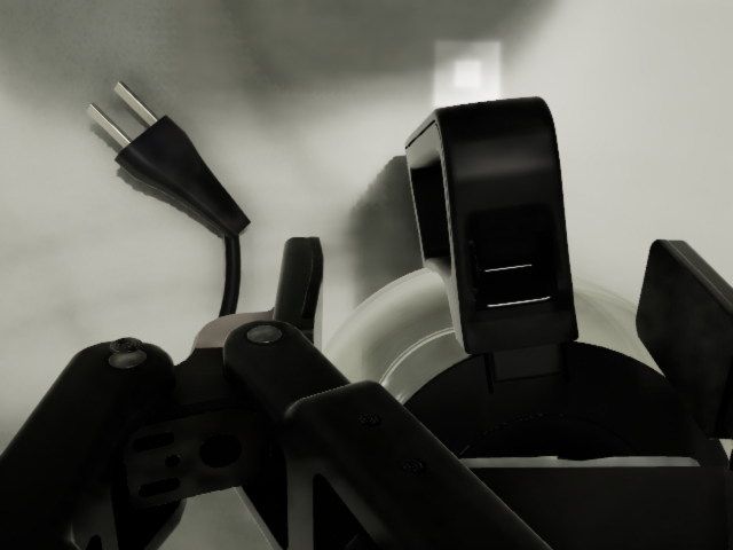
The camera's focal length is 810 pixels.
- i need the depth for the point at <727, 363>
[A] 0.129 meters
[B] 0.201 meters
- A
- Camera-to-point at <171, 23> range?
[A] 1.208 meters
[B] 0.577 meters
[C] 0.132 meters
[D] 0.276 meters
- D
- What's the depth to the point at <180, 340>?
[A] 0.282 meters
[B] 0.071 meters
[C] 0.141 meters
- A
